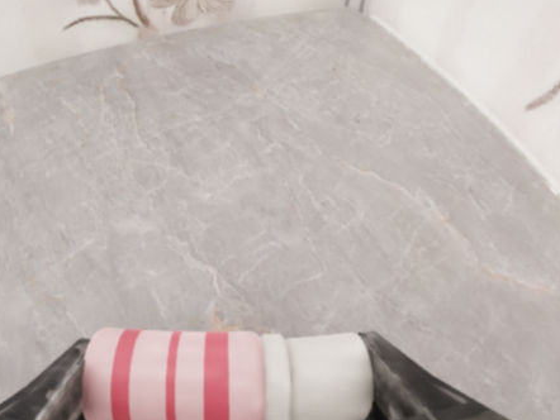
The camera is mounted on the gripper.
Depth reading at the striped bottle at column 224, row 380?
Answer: Around 8.3 centimeters.
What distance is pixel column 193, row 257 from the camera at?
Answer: Around 20.2 centimeters.
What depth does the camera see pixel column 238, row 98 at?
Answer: Around 28.3 centimeters.
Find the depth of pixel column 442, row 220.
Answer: Around 23.5 centimeters.
